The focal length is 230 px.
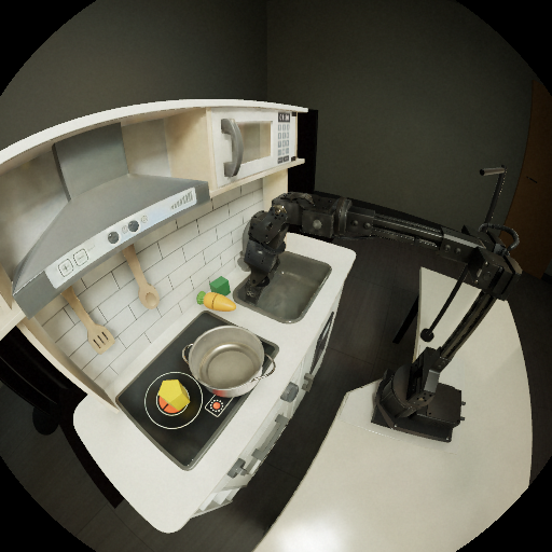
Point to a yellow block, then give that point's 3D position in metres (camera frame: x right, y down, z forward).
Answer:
(181, 398), at (-0.144, 0.187, 0.292)

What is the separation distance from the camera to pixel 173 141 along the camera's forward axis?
294 mm

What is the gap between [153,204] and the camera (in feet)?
0.73

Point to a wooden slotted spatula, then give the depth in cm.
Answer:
(96,328), 26.4 cm

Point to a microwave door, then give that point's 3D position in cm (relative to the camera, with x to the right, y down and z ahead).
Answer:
[257, 149], at (-3.5, -23.4, 37.3)

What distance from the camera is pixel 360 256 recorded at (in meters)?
1.65

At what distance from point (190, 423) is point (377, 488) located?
373mm

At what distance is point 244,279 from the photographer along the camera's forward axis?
1.824 feet

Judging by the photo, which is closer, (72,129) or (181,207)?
(72,129)

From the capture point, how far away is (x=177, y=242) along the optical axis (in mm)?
399

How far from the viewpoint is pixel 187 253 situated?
0.43 m

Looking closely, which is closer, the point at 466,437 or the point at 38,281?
the point at 38,281

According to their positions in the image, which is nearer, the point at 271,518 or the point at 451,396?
the point at 451,396

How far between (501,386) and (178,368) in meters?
0.85

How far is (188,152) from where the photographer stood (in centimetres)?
29.3

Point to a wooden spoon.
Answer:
[146, 298]

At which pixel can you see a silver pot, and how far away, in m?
(210, 359), 0.381 m

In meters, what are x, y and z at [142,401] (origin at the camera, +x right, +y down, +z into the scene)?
(-0.229, 0.216, 0.302)

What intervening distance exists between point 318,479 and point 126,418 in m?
0.36

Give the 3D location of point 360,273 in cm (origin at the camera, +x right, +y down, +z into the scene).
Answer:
(58.1, -1.9, 148.4)

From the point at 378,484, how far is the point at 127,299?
0.58 metres

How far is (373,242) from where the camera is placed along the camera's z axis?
182.7cm
